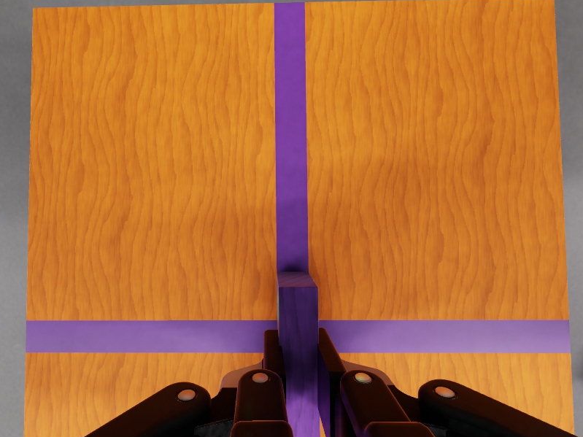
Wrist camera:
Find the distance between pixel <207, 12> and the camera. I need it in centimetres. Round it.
13 centimetres
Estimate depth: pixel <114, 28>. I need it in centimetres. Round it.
13 centimetres
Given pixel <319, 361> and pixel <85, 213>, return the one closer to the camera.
pixel <319, 361>
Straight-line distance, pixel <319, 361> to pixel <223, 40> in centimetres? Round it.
14 centimetres
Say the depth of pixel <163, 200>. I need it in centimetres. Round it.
13 centimetres
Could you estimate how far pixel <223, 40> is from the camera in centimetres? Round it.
13 centimetres
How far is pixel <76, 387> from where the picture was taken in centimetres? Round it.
13 centimetres
